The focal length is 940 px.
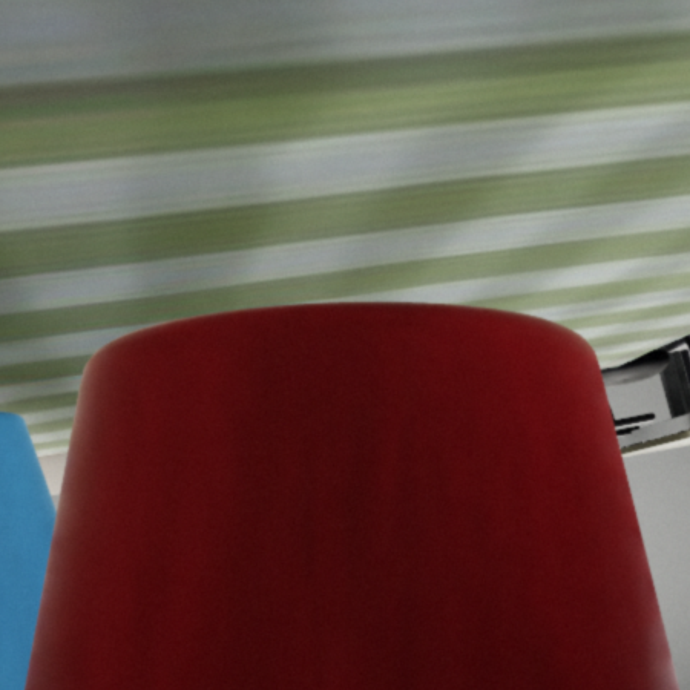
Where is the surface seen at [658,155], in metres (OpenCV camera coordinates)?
(0.079, -0.048, 0.235)

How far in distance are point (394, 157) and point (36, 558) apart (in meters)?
0.136

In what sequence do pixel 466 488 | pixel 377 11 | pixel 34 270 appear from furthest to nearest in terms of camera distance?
pixel 34 270
pixel 377 11
pixel 466 488

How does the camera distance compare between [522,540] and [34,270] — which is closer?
[522,540]

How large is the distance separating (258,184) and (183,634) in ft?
0.500

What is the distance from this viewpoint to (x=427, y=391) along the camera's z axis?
0.066m

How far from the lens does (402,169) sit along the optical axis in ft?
0.695

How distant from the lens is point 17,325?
0.284 m

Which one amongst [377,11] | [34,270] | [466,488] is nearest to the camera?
[466,488]

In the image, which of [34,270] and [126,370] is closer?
[126,370]

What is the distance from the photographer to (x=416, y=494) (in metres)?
0.064

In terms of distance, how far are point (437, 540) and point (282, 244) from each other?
0.635 feet

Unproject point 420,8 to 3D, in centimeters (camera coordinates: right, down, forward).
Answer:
(1.2, -5.2, 14.3)

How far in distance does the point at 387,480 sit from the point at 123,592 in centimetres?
2.0

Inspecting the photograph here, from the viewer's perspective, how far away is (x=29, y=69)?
0.140 m

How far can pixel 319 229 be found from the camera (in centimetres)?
24.4

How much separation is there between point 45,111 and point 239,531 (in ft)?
0.363

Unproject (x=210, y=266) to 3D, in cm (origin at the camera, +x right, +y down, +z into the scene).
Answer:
(-3.7, -2.2, 25.8)

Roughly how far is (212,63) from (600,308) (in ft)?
1.052

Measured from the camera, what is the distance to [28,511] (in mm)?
248

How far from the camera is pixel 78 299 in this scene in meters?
0.267

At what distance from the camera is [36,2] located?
12.4 centimetres
